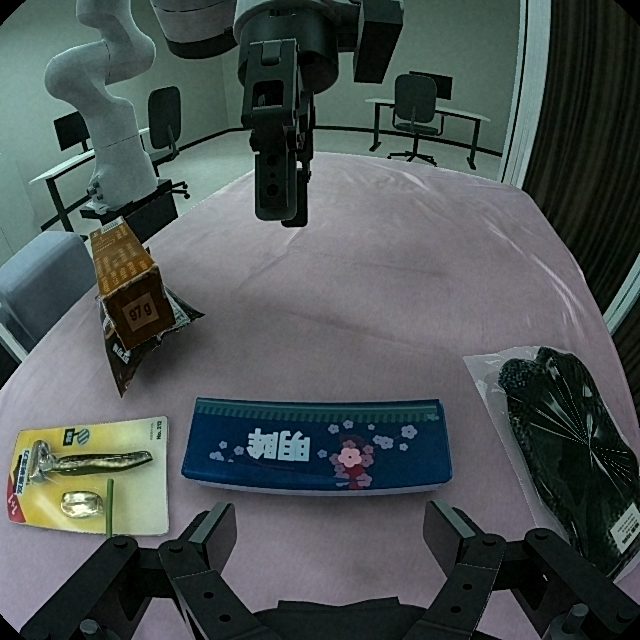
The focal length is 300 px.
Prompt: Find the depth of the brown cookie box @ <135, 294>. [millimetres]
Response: 181

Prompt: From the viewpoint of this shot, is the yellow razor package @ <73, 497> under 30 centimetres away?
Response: Yep.

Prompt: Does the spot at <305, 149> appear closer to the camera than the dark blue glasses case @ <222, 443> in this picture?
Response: Nope.

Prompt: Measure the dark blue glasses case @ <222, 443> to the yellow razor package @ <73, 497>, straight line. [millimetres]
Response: 140

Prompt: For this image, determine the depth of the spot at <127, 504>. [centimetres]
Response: 15.4

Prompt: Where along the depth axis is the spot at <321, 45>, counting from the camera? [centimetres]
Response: 13.9

